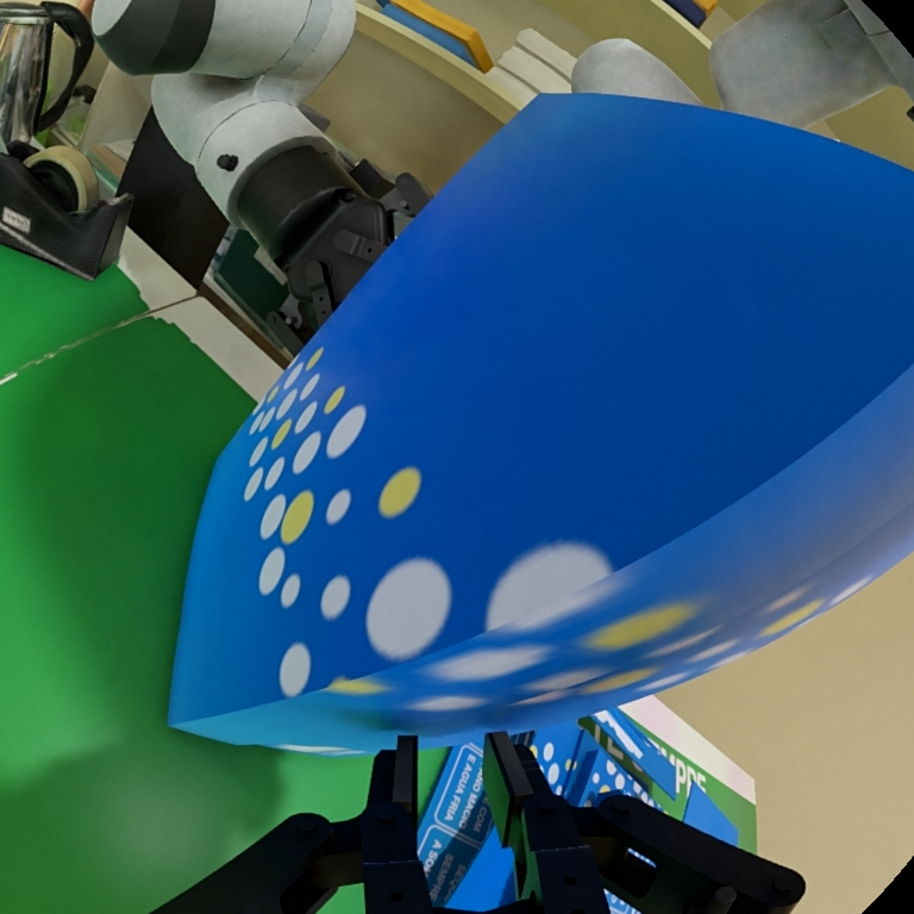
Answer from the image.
Question: Advance the TCP 2 centimetres along its approach direction: would it remain short of the surface at (x=242, y=64)? (Y/N)
Answer: Y

Question: Relative move from jaws to the surface at (x=299, y=444)? Roughly is fine. Write numbers in words.
Answer: Five centimetres left, eleven centimetres up and three centimetres forward

Question: Move the jaws to point at the surface at (x=340, y=336): how far each way? Roughly is fine. Write numbers in words.
Answer: Four centimetres left and fifteen centimetres up

Question: Looking at the image, is the surface at (x=242, y=64) situated on the gripper's left or right?
Answer: Left

Question: By how much should the gripper move forward to bring its tips level with the surface at (x=340, y=336)? Roughly is fine. Write numbers in words.
Answer: Six centimetres

Question: How much higher or lower than the tool line is the surface at (x=242, y=64), as seen by the wrist camera? Roughly is fine. Write numbers in words.
Answer: Thirty-four centimetres up

